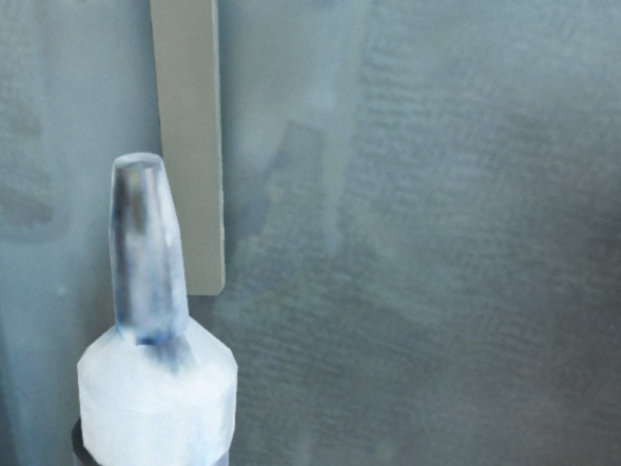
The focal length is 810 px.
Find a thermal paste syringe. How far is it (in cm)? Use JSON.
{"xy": [155, 433], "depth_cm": 8.2}
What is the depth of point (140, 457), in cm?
8.4
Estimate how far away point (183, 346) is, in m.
0.08
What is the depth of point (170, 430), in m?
0.08
